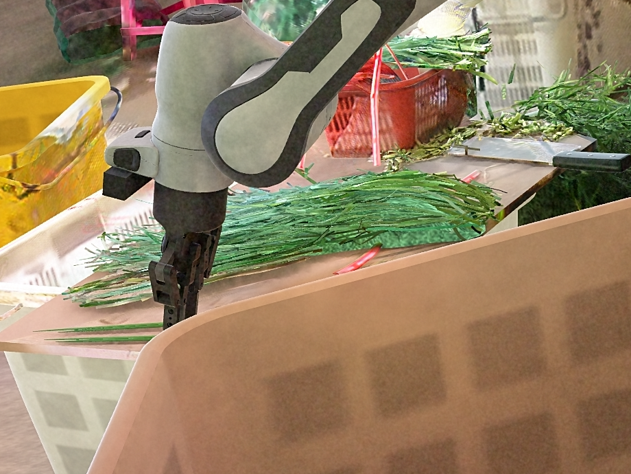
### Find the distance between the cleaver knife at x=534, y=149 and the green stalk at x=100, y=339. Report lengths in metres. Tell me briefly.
I'd say 0.66m.

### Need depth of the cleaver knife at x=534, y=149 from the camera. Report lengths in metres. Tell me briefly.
Close to 2.39m.

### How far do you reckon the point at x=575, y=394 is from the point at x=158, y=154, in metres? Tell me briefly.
Close to 0.87m.

